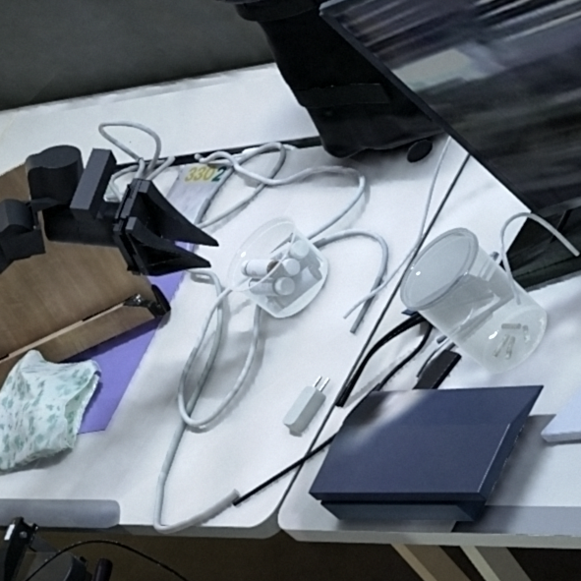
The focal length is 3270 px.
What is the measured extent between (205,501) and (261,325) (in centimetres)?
28.0

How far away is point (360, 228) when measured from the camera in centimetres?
409.0

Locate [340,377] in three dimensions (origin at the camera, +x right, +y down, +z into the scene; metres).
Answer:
(0.060, 0.103, 3.899)

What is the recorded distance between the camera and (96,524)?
13.549 feet

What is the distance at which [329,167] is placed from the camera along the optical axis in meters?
4.221

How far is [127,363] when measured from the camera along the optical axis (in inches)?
169.90

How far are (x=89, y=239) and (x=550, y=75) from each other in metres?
0.828

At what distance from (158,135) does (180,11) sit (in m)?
0.196

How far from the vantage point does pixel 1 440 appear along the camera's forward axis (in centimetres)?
437.5

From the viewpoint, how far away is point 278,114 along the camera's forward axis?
175.21 inches

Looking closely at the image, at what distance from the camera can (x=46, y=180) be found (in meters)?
4.001

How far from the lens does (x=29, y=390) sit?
435.2 centimetres

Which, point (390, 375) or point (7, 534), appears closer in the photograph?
point (390, 375)

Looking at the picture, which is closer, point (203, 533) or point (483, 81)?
point (483, 81)

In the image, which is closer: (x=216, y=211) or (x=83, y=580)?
(x=83, y=580)

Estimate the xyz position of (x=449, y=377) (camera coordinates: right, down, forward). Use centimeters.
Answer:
(18.1, 10.0, 372.2)

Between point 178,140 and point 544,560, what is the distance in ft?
2.610

